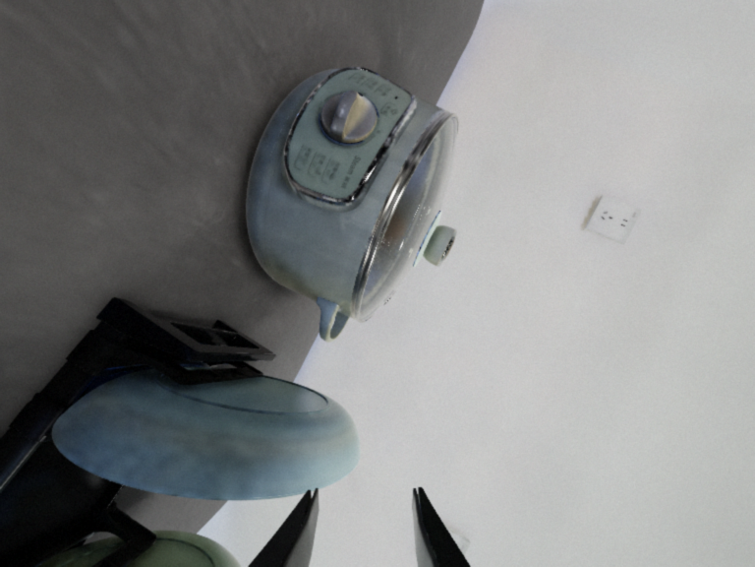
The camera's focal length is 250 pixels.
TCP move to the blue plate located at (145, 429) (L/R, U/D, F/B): 105 millimeters left; 10 millimeters up; 21 millimeters forward.
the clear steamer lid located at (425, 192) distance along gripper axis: 134 millimeters.
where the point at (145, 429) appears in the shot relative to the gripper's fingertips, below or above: Above.
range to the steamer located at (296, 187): 176 millimeters.
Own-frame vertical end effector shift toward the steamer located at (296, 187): Up.
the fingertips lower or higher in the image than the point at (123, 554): Higher.
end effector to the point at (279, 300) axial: 285 millimeters.
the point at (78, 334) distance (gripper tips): 206 millimeters.
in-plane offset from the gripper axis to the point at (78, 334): 190 millimeters left; 36 millimeters up.
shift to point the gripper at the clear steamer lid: 43 millimeters right; 131 millimeters up.
